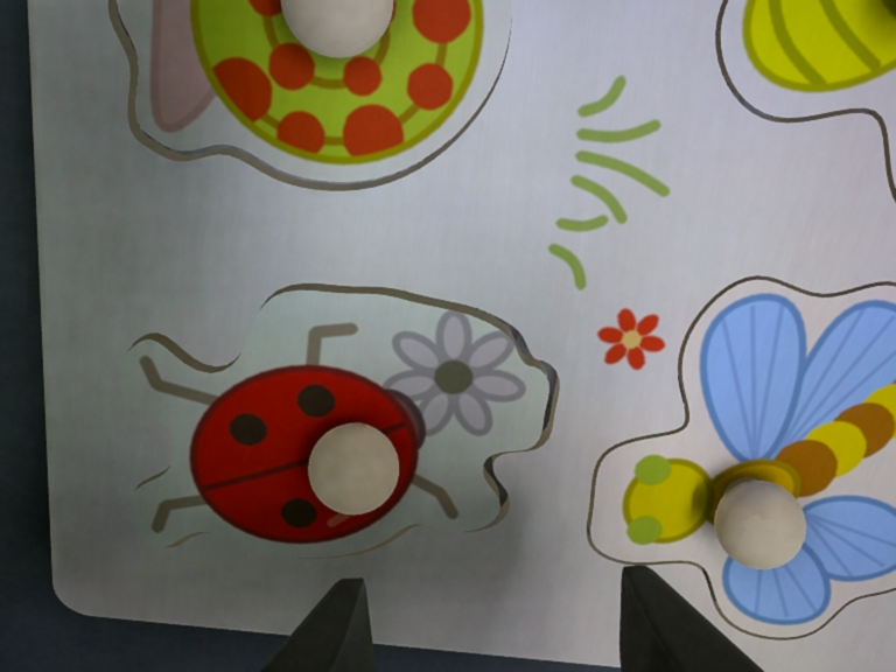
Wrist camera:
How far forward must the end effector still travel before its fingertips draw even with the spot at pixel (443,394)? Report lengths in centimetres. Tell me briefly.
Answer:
The spot at pixel (443,394): 3.3 cm.
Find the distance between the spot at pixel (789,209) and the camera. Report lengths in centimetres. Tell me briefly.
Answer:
Roughly 12.7 cm from the viewpoint.
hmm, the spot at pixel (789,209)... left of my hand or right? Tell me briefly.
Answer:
Hmm, right.
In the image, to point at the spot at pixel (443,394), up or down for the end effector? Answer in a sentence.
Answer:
Go up.
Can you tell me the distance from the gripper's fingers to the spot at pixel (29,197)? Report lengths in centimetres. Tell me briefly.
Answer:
About 8.4 cm straight-line.
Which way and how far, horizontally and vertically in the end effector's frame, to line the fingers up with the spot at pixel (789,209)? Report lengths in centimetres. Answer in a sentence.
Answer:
The alignment correction needed for the spot at pixel (789,209) in the gripper's frame is 4.0 cm to the right and 3.8 cm up.
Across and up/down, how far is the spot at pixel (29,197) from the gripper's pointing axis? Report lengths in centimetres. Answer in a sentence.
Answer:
You'd move 6.3 cm to the left and 3.7 cm up.
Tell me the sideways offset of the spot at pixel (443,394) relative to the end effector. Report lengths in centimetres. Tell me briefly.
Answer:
Looks like 0.6 cm to the left.
